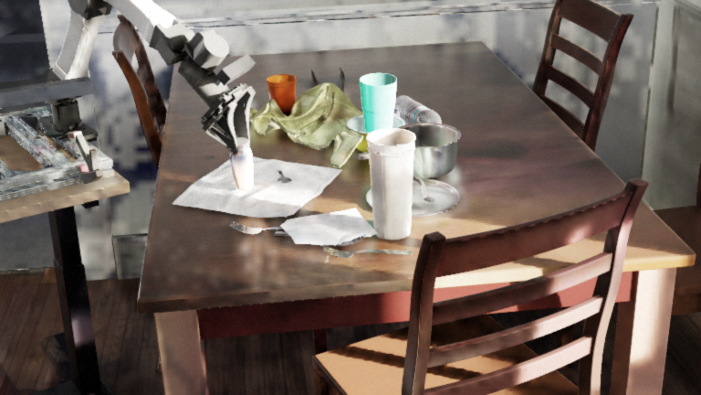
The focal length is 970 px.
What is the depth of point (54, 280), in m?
3.339
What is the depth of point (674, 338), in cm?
289.1
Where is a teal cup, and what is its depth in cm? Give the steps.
Pixel: (373, 110)
Edge pixels: (361, 102), (395, 102)
Size in the image = 395 − 361 = 34 px
Physical size ≈ 7.8 cm
Depth = focal length × physical size / size in the image = 970 × 7.8 / 34 = 222.5 cm
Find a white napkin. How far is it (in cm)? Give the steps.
Pixel: (350, 229)
Edge pixels: (289, 235), (367, 223)
Size in the image = √((367 − 289)² + (235 − 223)²) = 79 px
Physical size ≈ 16.1 cm
Depth = focal length × physical size / size in the image = 970 × 16.1 / 79 = 197.7 cm
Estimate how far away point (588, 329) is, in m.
1.790
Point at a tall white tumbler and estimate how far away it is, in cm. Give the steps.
Pixel: (390, 176)
Edge pixels: (391, 128), (391, 239)
Size in the image = 239 − 128 = 111 px
Physical size ≈ 21.1 cm
Depth = focal length × physical size / size in the image = 970 × 21.1 / 111 = 184.4 cm
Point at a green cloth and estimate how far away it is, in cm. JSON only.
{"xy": [317, 122], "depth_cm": 236.7}
